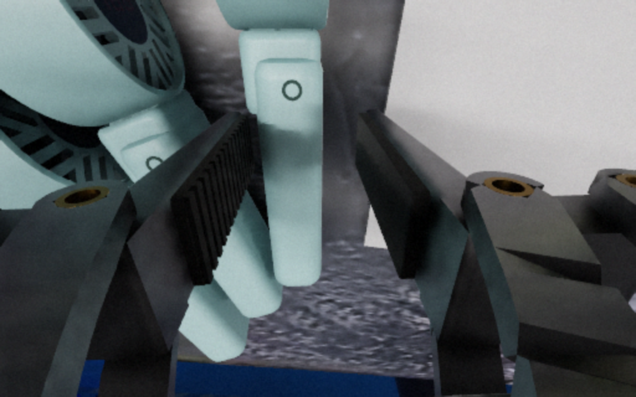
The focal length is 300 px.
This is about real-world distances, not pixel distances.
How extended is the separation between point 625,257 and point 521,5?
5.27 inches

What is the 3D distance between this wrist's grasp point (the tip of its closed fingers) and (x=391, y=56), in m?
0.066

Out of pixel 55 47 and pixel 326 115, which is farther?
pixel 326 115

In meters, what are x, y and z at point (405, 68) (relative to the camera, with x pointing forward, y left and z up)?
(0.139, -0.041, 0.060)

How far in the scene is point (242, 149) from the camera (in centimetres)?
9.5

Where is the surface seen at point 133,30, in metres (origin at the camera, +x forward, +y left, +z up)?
(0.101, 0.062, 0.057)

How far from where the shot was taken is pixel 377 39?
13.6cm

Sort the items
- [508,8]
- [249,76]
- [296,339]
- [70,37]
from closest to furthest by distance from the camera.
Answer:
[70,37]
[249,76]
[508,8]
[296,339]

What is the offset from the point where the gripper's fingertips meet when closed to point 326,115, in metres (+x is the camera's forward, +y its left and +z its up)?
(0.040, -0.009, 0.020)

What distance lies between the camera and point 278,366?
0.808 feet

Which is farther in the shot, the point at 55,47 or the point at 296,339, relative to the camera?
the point at 296,339

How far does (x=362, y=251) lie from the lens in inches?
7.59

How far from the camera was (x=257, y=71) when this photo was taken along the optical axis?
94mm

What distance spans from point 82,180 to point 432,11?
155 mm

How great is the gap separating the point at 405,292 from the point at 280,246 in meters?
0.121

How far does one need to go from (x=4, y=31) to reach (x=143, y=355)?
0.277ft

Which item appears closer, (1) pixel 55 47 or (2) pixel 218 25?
(1) pixel 55 47

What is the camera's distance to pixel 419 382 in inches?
22.39

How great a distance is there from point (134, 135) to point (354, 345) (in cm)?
21.3

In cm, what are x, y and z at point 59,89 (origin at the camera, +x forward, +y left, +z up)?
(8.4, 7.3, 3.1)

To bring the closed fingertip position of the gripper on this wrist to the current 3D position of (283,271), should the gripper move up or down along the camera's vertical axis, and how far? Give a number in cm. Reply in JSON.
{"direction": "down", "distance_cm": 5.5}

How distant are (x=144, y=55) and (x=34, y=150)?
0.053 meters

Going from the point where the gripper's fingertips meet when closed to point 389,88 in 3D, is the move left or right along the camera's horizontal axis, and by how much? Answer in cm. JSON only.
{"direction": "right", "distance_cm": 3.9}

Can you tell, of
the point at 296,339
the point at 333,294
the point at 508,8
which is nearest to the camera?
the point at 508,8

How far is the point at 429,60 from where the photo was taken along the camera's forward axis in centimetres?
13.8

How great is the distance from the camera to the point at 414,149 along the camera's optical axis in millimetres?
69

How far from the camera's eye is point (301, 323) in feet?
0.731
